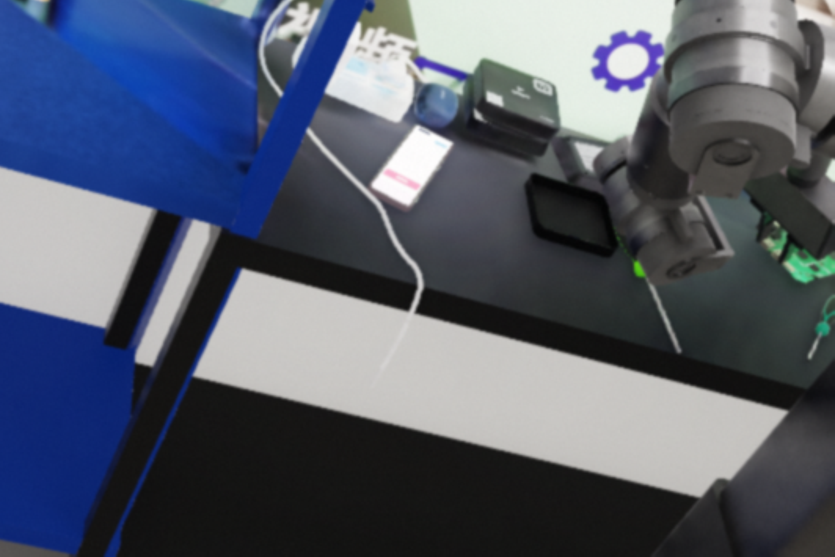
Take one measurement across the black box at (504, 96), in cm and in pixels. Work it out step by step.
Actual span ≈ 11.6 cm
Endpoints: (474, 85), (560, 117)
Apparent span = sqrt((560 - 474)^2 + (117 - 85)^2) = 92 px
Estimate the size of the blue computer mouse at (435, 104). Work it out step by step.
Actual span ≈ 5.5 cm
Endpoints: (416, 98), (456, 111)
Apparent span = sqrt((456 - 416)^2 + (111 - 98)^2) = 42 px
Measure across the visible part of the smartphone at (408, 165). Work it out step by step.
Actual span ≈ 5.8 cm
Endpoints: (390, 153), (430, 181)
Apparent span = sqrt((430 - 390)^2 + (181 - 153)^2) = 49 px
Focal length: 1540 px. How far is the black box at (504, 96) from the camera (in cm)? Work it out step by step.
Distance from the camera = focal length * actual span / apparent span = 1540 * 11.6 / 92 = 194.2 cm
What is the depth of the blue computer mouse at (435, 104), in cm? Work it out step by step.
Distance from the camera = focal length * actual span / apparent span = 1540 * 5.5 / 42 = 201.7 cm
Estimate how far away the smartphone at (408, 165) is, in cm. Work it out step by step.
Distance from the camera = focal length * actual span / apparent span = 1540 * 5.8 / 49 = 182.3 cm
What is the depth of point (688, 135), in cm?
115.9
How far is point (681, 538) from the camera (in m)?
1.69
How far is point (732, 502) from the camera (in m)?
1.63
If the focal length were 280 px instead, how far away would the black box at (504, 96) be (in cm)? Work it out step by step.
Distance from the camera = focal length * actual span / apparent span = 280 * 11.6 / 92 = 35.3 cm
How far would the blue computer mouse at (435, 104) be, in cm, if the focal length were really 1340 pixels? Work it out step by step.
Distance from the camera = focal length * actual span / apparent span = 1340 * 5.5 / 42 = 175.5 cm
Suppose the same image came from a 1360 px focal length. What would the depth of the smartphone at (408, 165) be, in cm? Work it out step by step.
Distance from the camera = focal length * actual span / apparent span = 1360 * 5.8 / 49 = 161.0 cm
